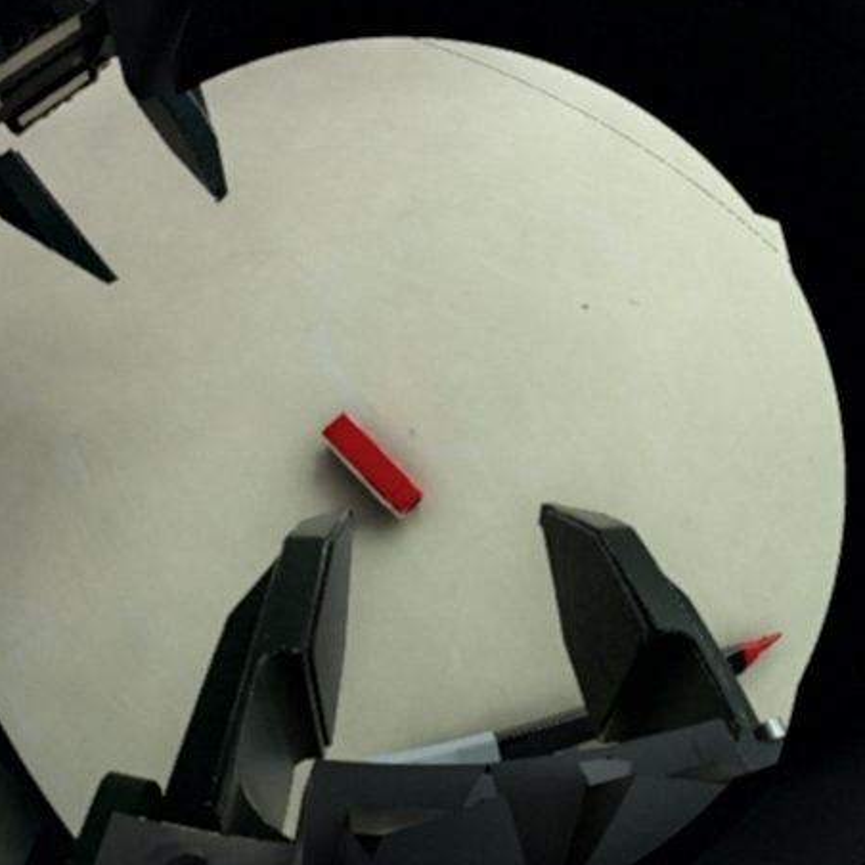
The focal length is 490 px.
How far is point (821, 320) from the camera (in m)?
0.01
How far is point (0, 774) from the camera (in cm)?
23.4
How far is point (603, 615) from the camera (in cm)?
7.1
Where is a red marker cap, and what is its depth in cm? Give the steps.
Pixel: (395, 490)
Opposite edges: (331, 422), (414, 506)
Size in pixels = √((414 - 331)² + (506 - 422)²) = 118 px
Actual size ≈ 3.6 cm
Distance from the camera = focal length · actual size / size in pixels = 490 · 3.6 / 118 = 14.9 cm
